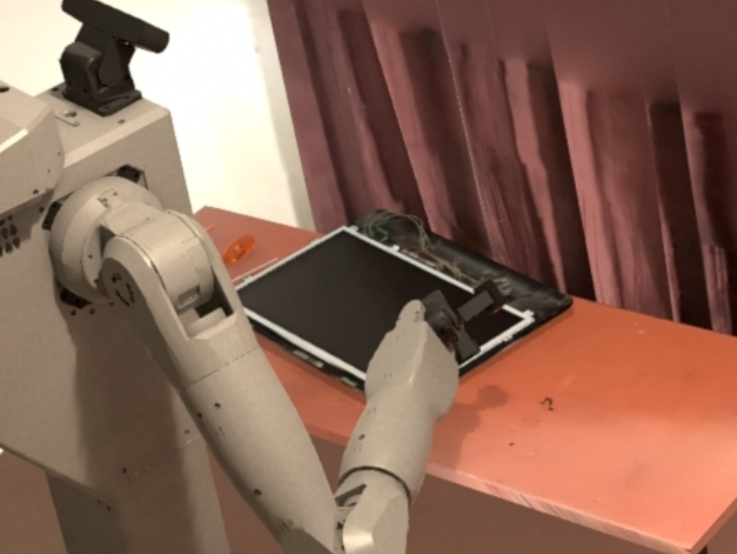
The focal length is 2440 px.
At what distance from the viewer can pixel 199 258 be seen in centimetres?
289.3

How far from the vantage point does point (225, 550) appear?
3.34 metres

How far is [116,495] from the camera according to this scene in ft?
10.41

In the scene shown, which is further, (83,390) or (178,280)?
(83,390)

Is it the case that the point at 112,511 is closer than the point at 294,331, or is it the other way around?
the point at 112,511

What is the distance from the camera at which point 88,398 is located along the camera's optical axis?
10.136 feet

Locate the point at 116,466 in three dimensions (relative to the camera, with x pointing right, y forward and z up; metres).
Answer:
(-0.326, 3.157, -0.245)

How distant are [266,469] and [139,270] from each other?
27.8 cm

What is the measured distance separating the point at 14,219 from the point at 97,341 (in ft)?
0.73

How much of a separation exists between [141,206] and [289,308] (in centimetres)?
94.1

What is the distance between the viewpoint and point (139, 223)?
2.92 m

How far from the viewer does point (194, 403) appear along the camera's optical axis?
9.496 ft

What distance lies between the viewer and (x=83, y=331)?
3047mm

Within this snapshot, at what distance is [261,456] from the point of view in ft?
9.45

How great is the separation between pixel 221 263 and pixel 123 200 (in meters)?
0.15

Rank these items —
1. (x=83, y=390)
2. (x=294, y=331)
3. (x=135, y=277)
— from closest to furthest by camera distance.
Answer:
(x=135, y=277) < (x=83, y=390) < (x=294, y=331)

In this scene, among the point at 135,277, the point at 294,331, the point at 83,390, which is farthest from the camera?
the point at 294,331

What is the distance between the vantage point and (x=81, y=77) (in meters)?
3.01

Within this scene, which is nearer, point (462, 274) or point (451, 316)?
point (451, 316)

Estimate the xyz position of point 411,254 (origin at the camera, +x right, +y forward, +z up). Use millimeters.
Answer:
(69, 3965, 37)

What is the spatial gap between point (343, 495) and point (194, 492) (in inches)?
12.34

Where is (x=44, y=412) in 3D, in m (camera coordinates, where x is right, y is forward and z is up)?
(-0.405, 3.050, -0.170)

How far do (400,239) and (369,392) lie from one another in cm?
86.3
